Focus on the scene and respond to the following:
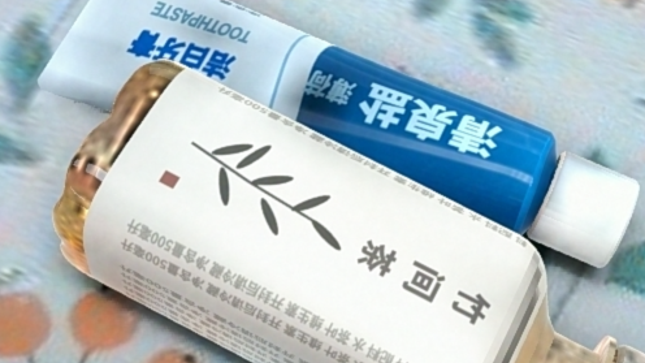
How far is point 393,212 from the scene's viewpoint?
0.321 metres

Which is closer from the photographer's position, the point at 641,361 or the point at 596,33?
the point at 641,361

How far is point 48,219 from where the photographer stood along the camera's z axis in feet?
1.243

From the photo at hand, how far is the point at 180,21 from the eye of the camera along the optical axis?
40.1 centimetres

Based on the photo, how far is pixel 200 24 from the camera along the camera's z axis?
1.311 feet

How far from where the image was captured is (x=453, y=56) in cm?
41.4

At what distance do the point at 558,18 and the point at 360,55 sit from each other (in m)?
0.074

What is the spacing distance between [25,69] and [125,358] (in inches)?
4.22

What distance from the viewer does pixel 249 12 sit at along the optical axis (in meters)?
0.404

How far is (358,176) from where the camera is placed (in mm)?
326

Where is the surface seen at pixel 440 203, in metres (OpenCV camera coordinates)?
(0.033, 0.006, 0.327)

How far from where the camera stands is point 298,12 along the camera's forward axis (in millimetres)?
418

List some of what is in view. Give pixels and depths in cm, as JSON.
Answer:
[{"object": "yellow drink bottle", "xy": [424, 361], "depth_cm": 30.6}]

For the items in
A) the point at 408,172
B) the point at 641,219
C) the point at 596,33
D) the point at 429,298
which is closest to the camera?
the point at 429,298

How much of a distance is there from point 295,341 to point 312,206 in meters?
0.036

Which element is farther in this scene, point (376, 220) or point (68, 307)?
point (68, 307)

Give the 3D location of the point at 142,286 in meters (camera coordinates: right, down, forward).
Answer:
(-0.051, 0.030, 0.336)

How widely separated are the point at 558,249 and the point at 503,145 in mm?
38
